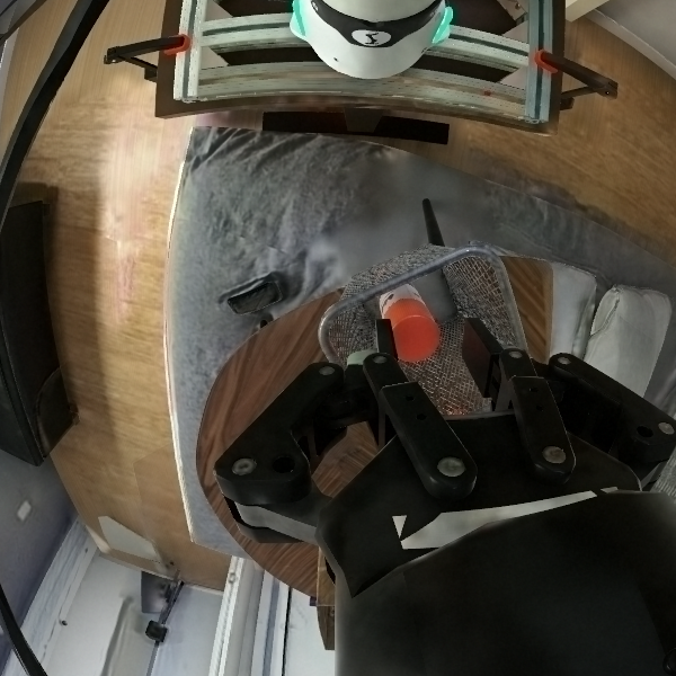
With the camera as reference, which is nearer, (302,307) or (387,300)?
(387,300)

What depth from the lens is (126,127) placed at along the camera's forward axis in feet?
3.582

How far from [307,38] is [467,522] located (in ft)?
1.487

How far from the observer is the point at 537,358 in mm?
299

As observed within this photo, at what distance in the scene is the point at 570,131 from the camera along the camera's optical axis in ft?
3.321

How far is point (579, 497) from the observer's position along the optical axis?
2.44 inches

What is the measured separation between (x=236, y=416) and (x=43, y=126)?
5.930 feet

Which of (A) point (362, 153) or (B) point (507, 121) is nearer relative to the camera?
(B) point (507, 121)

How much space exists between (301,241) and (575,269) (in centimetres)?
62.4

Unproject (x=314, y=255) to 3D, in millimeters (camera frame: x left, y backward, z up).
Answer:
(52, -775, 182)

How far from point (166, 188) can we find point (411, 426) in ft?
4.744

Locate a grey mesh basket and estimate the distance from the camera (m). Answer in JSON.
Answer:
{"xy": [436, 296], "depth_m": 0.276}

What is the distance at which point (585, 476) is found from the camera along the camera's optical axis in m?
0.067

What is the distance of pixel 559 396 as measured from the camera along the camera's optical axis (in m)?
0.116

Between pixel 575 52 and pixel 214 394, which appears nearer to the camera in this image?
pixel 214 394

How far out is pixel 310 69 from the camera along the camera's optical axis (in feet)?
1.166

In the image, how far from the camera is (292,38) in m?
0.340

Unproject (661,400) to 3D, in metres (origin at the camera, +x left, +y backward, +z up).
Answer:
(-1.187, -0.918, -0.236)
